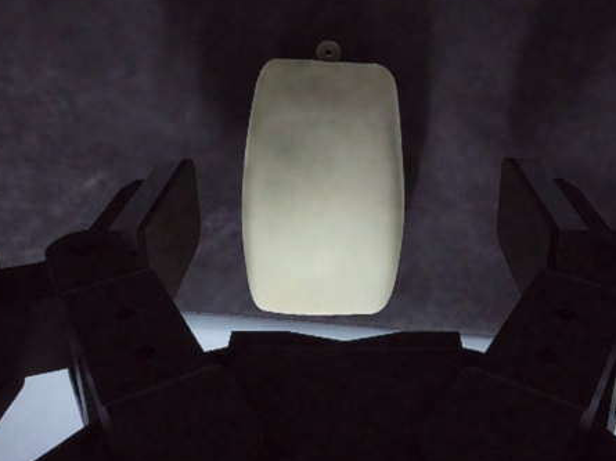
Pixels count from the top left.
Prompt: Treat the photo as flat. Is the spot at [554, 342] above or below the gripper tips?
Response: below

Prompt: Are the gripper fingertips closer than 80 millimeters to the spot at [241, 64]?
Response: yes

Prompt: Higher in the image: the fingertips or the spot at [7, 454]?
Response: the fingertips

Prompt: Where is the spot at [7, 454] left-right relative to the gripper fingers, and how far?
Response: left 110 millimeters

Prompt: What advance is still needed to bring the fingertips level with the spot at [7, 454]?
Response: approximately 22 millimeters

